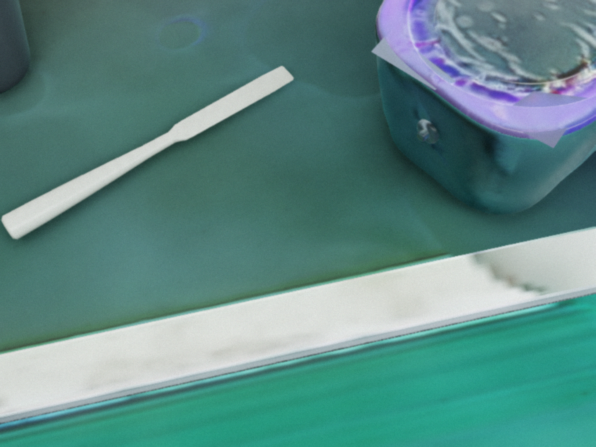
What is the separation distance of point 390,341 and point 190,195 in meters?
0.17

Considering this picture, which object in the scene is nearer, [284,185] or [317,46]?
[284,185]

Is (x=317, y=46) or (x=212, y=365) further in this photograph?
(x=317, y=46)

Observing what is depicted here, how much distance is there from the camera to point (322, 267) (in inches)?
16.87

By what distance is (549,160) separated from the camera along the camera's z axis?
365 millimetres

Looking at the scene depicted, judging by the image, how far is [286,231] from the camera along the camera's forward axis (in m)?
0.44

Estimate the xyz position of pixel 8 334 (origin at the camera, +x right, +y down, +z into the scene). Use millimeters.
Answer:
(-181, 70, 421)

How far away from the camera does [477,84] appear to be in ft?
1.20

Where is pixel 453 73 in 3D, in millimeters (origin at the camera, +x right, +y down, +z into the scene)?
(86, -83, 370)

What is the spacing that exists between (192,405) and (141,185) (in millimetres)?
160

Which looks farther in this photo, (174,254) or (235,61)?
(235,61)

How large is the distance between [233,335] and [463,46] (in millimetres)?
216

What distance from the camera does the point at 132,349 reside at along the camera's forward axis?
41.1 cm

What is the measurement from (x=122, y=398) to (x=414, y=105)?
0.25 metres

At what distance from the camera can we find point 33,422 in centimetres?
40.1

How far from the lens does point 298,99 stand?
0.50 metres

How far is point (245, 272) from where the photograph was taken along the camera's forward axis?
43.1cm

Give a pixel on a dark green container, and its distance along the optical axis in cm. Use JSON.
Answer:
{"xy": [450, 150], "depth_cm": 39.4}
